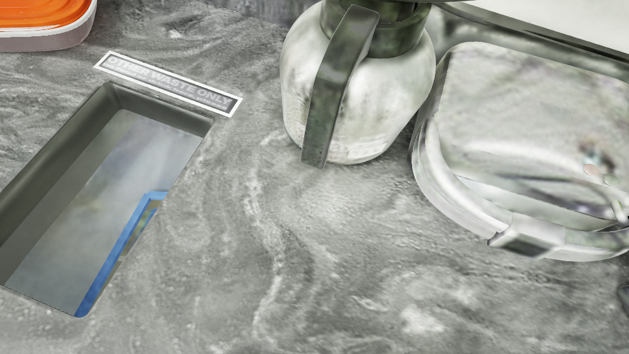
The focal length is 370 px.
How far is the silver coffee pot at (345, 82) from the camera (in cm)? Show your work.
Actual span ≈ 14.6 cm
Edge pixels: (280, 87), (434, 76)
Span in the image = √((434 - 280)² + (87 - 76)²) = 154 px
Distance from the camera = focal length × actual span / span in the image = 370 × 14.6 / 154 = 35.1 cm
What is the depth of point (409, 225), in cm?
39.0
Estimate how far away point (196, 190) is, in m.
0.385
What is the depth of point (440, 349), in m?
0.331
